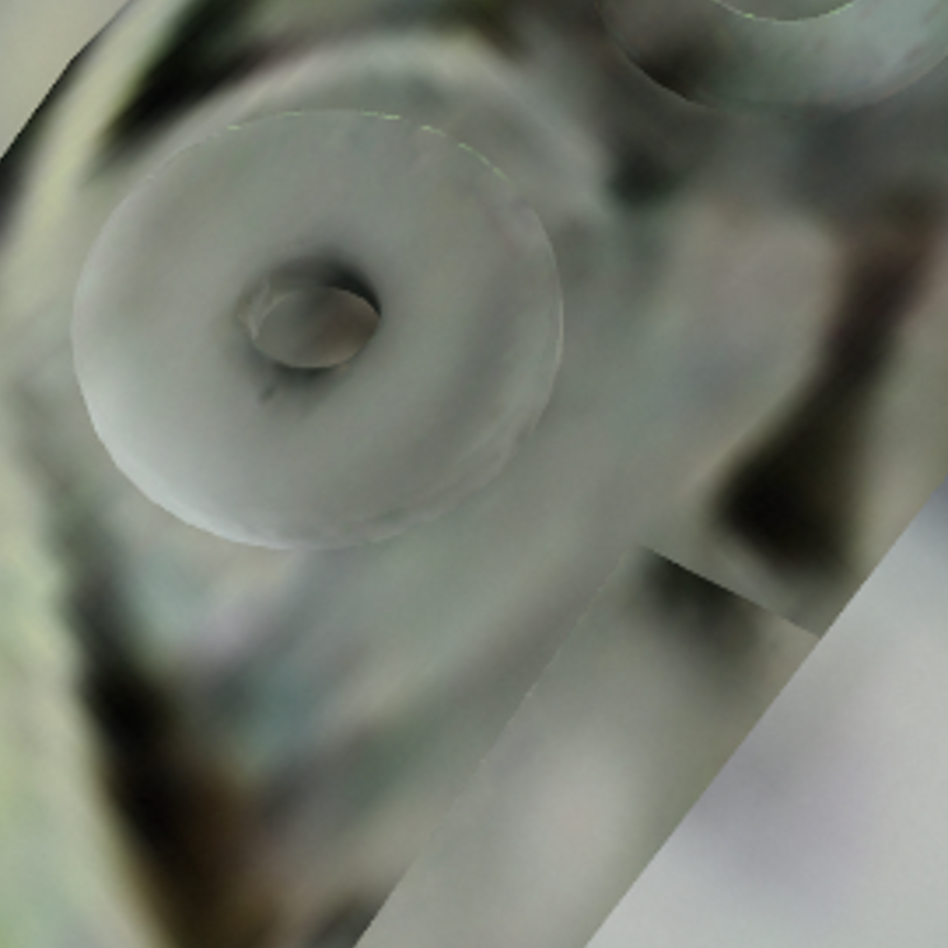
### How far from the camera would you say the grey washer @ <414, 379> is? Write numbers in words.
twenty-nine centimetres

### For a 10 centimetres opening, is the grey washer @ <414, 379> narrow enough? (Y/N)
Y

